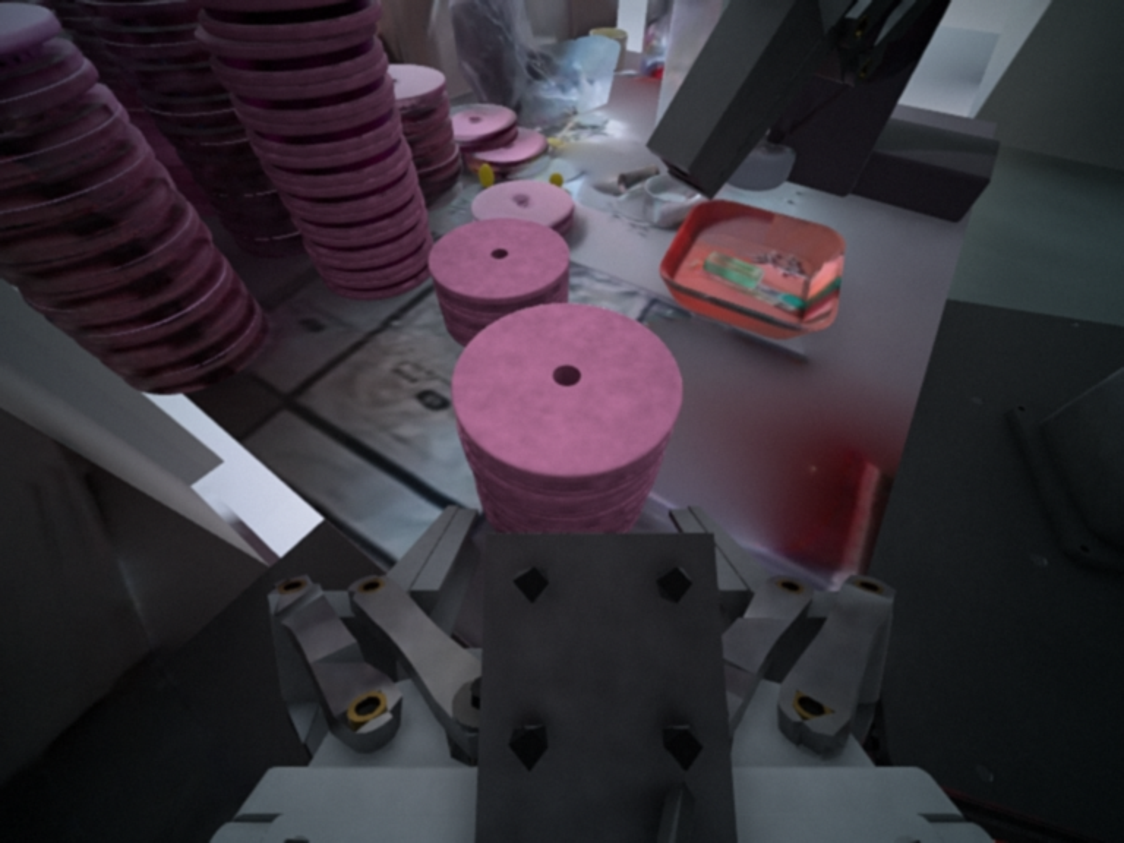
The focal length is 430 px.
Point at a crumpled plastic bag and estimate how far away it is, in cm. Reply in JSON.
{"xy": [524, 72], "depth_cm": 48.1}
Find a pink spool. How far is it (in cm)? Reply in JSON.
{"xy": [211, 305], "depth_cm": 24.4}
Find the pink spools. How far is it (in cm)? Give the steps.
Pixel: (371, 212)
Endpoints: (269, 176), (399, 110)
Size in pixels = sqrt((399 - 269)**2 + (176 - 110)**2) = 146 px
Actual size ~ 8.6 cm
Depth = focal length * actual size / size in pixels = 430 * 8.6 / 146 = 25.3 cm
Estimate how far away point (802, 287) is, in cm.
32.1
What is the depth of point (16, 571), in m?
0.48
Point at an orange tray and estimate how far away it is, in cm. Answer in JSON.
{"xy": [782, 240], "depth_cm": 34.7}
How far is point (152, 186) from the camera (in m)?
0.21
